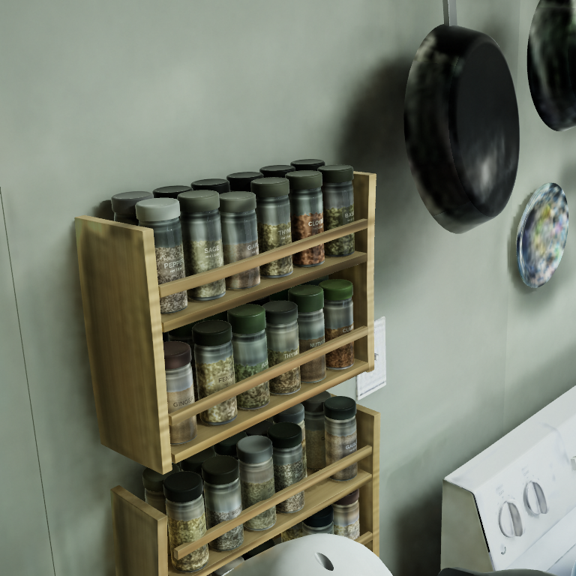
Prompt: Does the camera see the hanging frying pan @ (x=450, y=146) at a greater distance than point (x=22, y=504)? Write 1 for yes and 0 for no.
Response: 1

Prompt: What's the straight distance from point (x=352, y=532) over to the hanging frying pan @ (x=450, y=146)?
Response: about 501 mm

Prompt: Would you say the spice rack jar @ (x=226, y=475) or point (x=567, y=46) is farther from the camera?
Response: point (x=567, y=46)

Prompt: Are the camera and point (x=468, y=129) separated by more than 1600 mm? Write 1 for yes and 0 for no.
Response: 0

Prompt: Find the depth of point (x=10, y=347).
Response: about 755 mm

